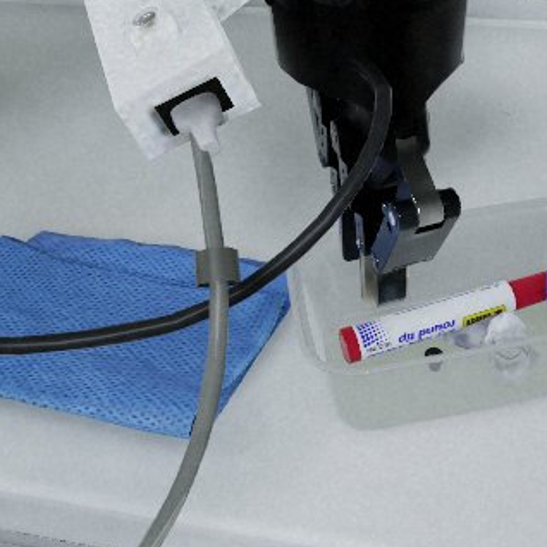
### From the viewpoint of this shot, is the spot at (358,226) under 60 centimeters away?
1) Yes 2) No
1

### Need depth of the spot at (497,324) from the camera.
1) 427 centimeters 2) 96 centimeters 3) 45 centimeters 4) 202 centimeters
3

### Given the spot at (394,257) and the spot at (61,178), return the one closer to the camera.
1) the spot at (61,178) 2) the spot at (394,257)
2

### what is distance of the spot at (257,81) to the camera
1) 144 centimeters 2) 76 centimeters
2

